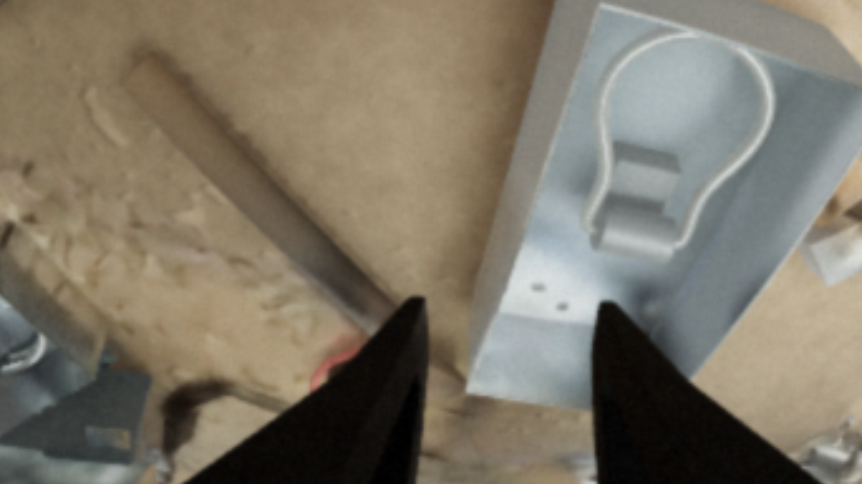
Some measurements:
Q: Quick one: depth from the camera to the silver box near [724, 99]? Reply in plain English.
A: Its depth is about 21.2 cm.
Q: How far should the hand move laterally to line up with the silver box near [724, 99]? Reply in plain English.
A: About 8.1 cm to the right.
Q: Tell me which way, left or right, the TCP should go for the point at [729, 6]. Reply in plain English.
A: From what I can see, right.
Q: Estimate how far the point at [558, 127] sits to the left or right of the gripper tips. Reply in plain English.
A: Close to 1.3 cm to the right.
